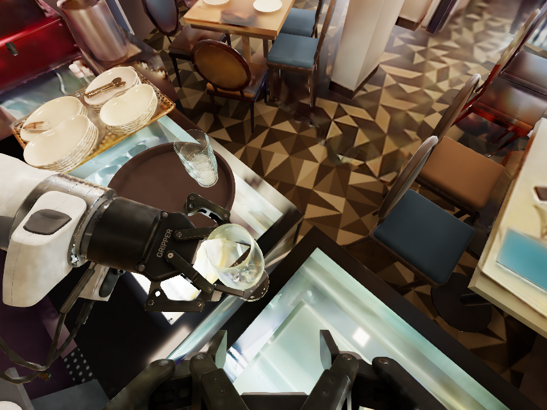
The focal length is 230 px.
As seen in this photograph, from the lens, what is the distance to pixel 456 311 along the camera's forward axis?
1.57 metres

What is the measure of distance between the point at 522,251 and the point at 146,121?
1572 mm

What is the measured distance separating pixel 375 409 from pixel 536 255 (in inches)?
54.31

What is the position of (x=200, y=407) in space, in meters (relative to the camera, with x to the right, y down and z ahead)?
(-0.033, 0.090, 0.103)

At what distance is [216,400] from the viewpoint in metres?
0.09

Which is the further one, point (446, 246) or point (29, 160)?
point (446, 246)

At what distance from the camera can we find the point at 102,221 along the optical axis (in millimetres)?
222

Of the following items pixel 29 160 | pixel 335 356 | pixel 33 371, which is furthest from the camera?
pixel 33 371

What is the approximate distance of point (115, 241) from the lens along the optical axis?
0.22 m

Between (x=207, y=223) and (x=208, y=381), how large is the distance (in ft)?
1.73

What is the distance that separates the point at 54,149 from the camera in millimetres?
656

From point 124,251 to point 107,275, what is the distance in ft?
0.33

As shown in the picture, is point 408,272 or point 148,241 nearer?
point 148,241

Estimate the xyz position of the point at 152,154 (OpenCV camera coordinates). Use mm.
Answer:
(-367, -153, 702)

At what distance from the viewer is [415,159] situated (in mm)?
1003

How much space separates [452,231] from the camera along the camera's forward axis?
136.6 centimetres

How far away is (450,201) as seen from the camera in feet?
5.08

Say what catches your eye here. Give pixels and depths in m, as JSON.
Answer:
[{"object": "stacked clear tumblers", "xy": [212, 177], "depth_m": 0.623}, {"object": "clear tumbler", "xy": [200, 146], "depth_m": 0.593}, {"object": "stemmed glass", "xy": [243, 250], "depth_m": 0.327}]
